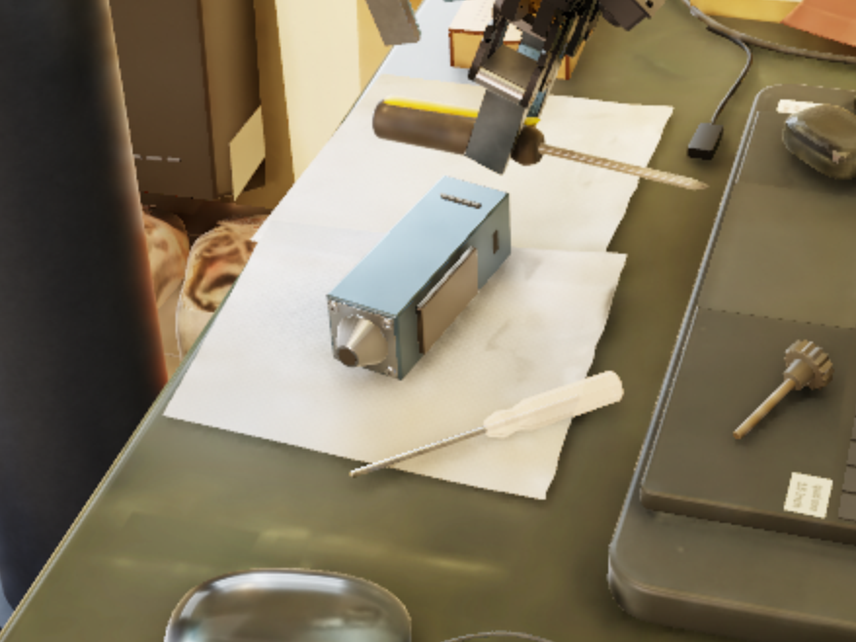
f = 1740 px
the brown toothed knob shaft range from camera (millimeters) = 830
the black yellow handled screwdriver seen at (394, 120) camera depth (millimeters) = 960
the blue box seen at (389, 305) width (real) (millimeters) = 58
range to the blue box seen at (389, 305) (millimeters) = 878
